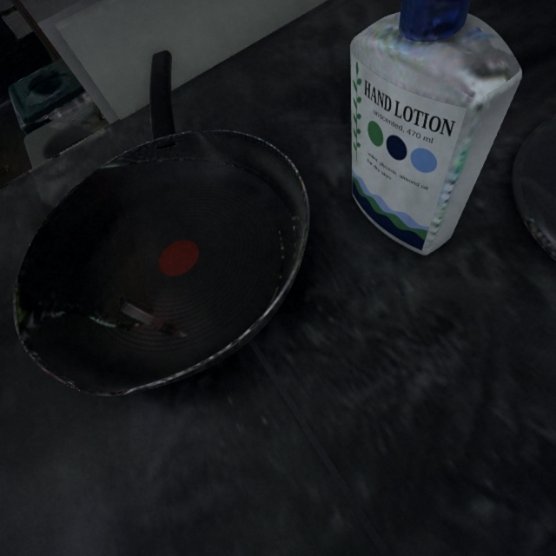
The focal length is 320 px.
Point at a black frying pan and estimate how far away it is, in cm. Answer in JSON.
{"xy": [220, 223], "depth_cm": 32.5}
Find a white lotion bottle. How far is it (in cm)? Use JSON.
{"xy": [465, 95], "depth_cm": 14.9}
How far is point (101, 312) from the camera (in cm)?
30.2
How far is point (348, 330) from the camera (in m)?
0.247
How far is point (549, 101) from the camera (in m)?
0.317
